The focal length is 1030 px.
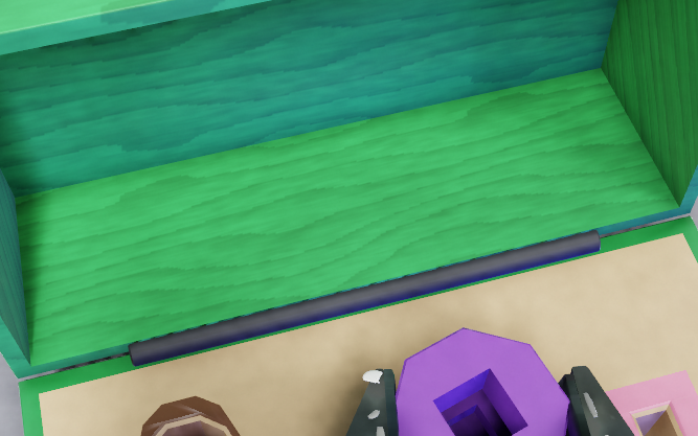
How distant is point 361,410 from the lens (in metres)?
0.118

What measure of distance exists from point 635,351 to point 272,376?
0.059m

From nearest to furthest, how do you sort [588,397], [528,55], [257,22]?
[588,397] < [257,22] < [528,55]

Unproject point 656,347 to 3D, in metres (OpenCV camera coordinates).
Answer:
(0.050, 0.021, 0.166)

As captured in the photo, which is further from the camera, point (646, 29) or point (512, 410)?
point (646, 29)

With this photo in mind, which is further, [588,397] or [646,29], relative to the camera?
[646,29]

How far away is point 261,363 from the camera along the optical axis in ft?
0.541

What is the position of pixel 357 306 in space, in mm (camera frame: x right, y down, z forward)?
(1, 15, 168)

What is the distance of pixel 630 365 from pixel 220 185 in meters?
0.075

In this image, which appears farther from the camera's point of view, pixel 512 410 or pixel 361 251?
pixel 361 251

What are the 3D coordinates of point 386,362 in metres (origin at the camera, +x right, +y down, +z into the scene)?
(0.006, 0.023, 0.165)

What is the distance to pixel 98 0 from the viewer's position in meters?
0.109

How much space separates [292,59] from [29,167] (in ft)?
0.159

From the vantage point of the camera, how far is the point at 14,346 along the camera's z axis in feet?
0.509

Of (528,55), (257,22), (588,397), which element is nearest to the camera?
(588,397)

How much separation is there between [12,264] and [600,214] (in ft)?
0.320

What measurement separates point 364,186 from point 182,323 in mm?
40

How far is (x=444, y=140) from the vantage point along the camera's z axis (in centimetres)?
18.5

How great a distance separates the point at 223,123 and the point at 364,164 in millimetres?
26

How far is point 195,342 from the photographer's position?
16.5 centimetres

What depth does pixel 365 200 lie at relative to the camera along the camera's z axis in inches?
7.00

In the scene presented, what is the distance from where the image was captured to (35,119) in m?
0.166

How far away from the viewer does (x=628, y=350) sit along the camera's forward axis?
166 millimetres
